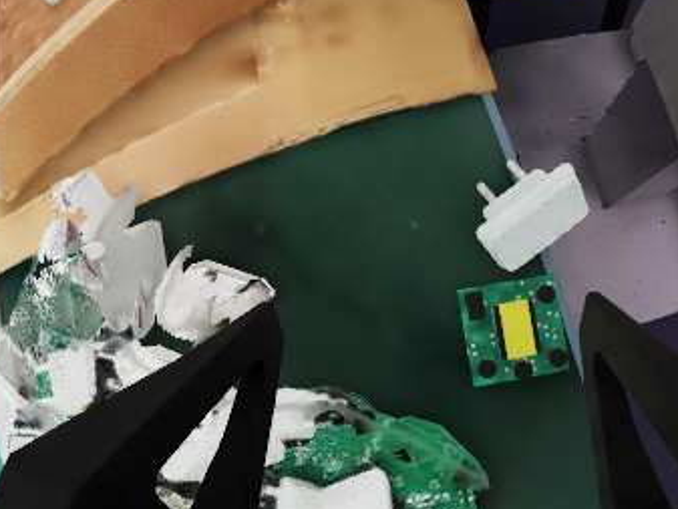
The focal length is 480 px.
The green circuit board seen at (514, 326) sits 20 centimeters from the camera.
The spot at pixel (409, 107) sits 23 centimeters from the camera.
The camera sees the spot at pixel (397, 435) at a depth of 19 centimeters.
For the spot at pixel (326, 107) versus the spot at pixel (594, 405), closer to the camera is the spot at pixel (594, 405).
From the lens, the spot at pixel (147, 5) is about 23 centimeters away.
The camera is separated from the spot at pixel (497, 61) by 73 centimeters.
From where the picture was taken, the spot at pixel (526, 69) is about 71 centimeters away.
